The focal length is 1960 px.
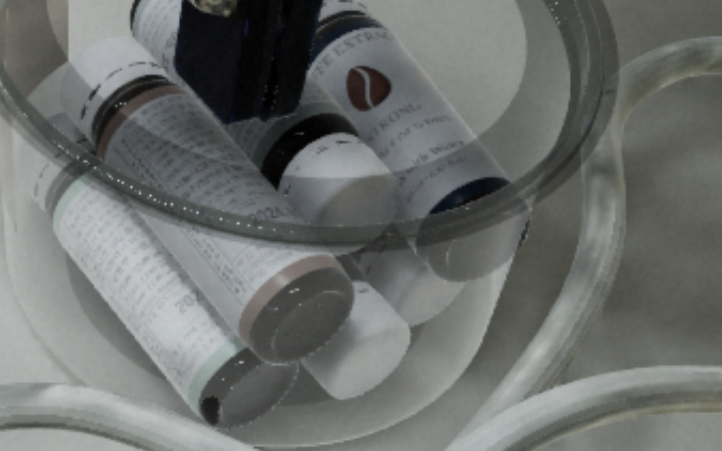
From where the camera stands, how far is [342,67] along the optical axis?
1.351 ft

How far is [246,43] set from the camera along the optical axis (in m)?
0.362

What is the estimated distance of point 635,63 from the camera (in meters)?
0.435

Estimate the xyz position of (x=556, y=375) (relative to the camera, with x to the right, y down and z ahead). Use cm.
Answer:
(3.6, 2.8, 36.7)

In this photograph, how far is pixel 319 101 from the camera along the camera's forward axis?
39.6cm

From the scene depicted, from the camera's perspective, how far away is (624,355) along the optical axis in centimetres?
43.1

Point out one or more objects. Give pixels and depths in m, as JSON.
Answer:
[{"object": "tangled cables", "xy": [543, 413], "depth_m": 0.331}]

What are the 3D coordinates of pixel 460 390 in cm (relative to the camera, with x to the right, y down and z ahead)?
(2.1, 3.5, 41.8)

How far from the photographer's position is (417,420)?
0.410 metres

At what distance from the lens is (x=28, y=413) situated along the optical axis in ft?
1.158

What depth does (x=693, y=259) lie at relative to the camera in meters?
0.454
